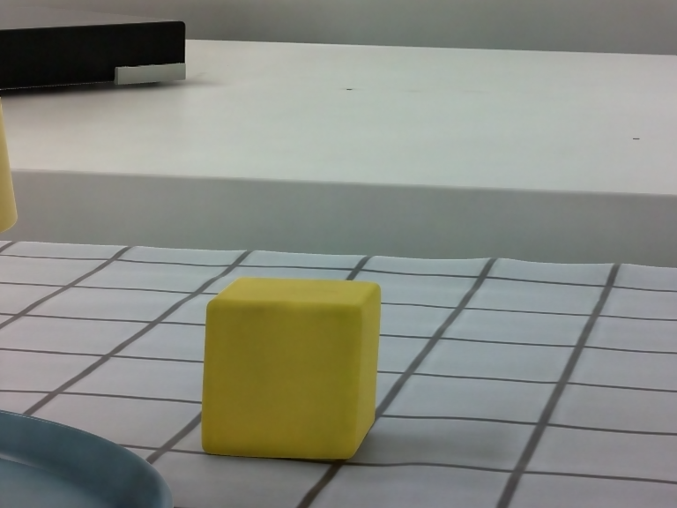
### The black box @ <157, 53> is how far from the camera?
Roughly 1200 millimeters.

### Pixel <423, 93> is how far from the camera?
Roughly 1188 millimeters.

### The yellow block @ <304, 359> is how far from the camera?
Roughly 540 millimeters.

